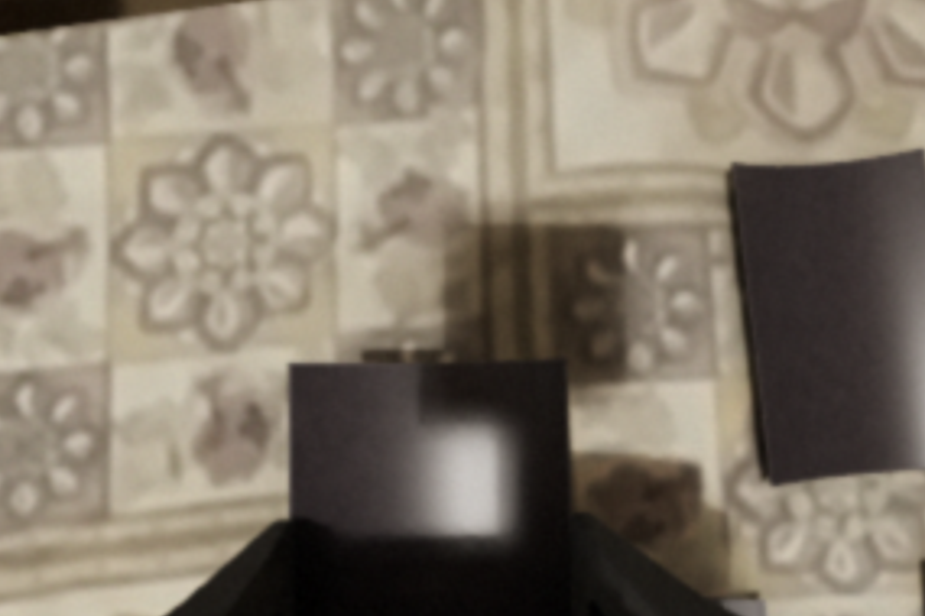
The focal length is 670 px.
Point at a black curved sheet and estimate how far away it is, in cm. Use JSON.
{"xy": [465, 588], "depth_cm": 12.0}
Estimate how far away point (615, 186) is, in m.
0.175
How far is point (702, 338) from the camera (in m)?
0.173
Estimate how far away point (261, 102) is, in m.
0.175
